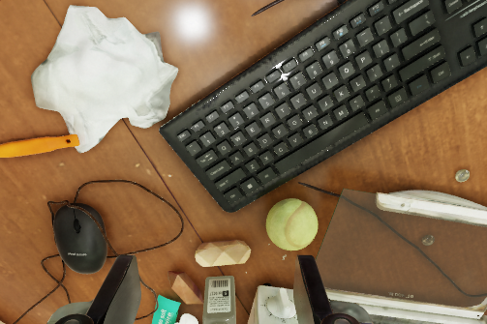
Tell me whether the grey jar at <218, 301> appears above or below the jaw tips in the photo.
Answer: below
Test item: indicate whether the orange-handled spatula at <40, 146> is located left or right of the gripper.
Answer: left
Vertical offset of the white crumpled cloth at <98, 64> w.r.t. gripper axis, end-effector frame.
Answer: up by 54 millimetres
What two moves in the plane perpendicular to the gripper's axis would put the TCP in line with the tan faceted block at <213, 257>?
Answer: left by 26 millimetres, down by 184 millimetres
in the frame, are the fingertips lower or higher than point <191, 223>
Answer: lower
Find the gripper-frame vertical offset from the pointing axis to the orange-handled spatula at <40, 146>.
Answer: down by 33 millimetres
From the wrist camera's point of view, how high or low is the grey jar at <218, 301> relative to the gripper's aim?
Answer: down by 236 millimetres
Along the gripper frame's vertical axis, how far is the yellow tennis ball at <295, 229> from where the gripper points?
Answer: down by 123 millimetres
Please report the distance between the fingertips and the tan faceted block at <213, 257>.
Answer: around 358 millimetres
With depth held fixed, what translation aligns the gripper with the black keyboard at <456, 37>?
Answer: right by 229 millimetres, up by 80 millimetres
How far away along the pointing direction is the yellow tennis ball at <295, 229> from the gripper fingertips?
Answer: around 269 millimetres
